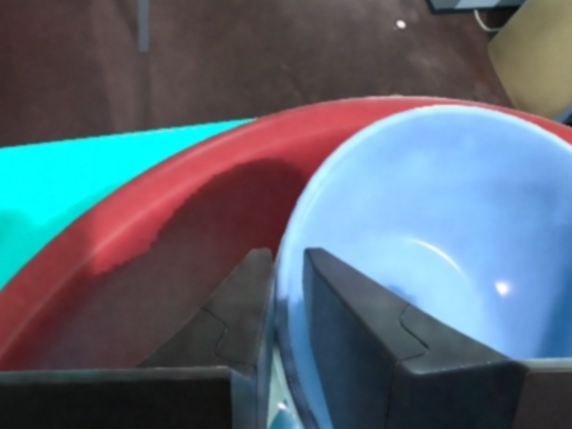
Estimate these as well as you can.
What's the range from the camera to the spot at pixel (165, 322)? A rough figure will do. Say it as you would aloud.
Twenty-three centimetres

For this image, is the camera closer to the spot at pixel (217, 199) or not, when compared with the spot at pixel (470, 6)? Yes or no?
Yes

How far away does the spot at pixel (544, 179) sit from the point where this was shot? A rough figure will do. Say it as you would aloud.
Thirteen centimetres

